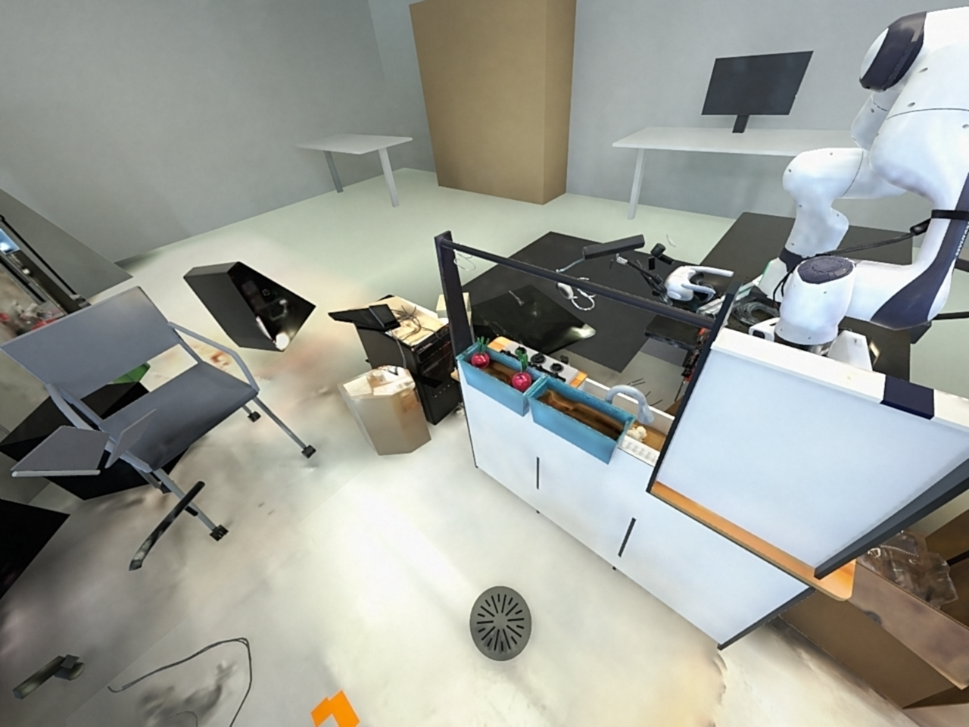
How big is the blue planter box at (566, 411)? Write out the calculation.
Real size ≈ 26.7 cm
Opposite edges: (529, 391), (622, 441)
Size in the image = √((622 - 529)² + (441 - 391)²) = 106 px
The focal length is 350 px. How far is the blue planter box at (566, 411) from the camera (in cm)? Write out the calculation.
Depth = focal length × real size / size in the image = 350 × 26.7 / 106 = 88.2 cm
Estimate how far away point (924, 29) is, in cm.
56.0
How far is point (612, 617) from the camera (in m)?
1.170
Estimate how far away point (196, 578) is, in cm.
137.2
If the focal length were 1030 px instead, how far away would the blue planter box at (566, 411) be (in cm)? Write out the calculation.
Depth = focal length × real size / size in the image = 1030 × 26.7 / 106 = 259.4 cm
